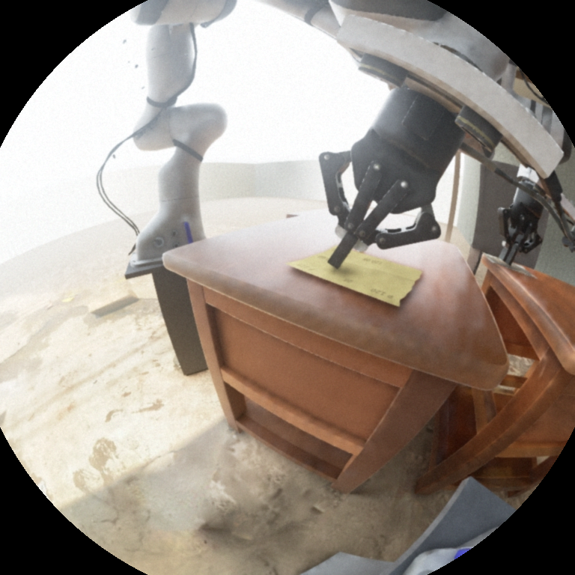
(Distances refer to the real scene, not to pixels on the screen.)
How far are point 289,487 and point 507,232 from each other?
0.713 m

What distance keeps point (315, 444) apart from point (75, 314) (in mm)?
1431

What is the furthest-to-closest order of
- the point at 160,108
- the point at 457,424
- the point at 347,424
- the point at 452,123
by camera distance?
the point at 457,424, the point at 160,108, the point at 347,424, the point at 452,123

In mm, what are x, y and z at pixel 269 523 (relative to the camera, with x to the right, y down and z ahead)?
(-38, 496, 269)

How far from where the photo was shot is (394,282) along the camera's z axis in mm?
190

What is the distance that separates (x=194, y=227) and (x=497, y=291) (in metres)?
0.699

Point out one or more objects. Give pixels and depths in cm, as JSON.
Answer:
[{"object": "yellow sandpaper sheet", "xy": [363, 277], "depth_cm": 20.1}]

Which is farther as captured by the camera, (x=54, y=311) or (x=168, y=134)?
(x=54, y=311)

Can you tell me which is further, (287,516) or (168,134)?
(168,134)

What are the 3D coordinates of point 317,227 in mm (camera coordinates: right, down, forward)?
(59, -120, 425)

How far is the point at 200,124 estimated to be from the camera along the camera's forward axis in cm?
36.7

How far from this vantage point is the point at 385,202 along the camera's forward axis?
6.22 inches

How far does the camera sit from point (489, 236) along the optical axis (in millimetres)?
688

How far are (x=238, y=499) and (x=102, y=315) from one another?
112.8cm

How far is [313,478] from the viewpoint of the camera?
1.233 ft

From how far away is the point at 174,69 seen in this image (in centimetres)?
24.9

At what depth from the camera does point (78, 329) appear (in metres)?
0.768

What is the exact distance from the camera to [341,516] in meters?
0.280
